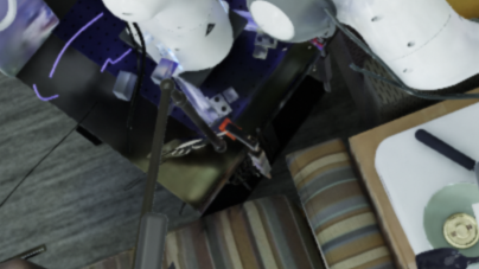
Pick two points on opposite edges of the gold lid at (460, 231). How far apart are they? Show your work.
Actual span ≈ 6.6 cm
Opposite edges: (454, 213), (466, 248)
Apparent span = √((466 - 454)² + (248 - 213)²) = 37 px
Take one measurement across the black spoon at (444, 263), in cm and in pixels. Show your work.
Actual span ≈ 9.7 cm
Opposite edges: (416, 263), (474, 263)
Apparent span = 474 - 416 = 58 px
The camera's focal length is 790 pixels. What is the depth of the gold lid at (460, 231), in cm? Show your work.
Distance from the camera = focal length · actual span / apparent span = 790 · 6.6 / 37 = 140.9 cm
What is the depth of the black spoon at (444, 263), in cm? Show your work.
Distance from the camera = focal length · actual span / apparent span = 790 · 9.7 / 58 = 132.1 cm
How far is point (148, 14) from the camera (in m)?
1.222
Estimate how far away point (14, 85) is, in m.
2.526
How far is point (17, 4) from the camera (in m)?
1.558
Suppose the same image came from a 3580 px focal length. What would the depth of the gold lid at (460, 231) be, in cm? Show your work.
Distance from the camera = focal length · actual span / apparent span = 3580 · 6.6 / 37 = 638.6 cm
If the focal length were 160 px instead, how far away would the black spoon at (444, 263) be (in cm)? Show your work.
Distance from the camera = focal length · actual span / apparent span = 160 · 9.7 / 58 = 26.8 cm
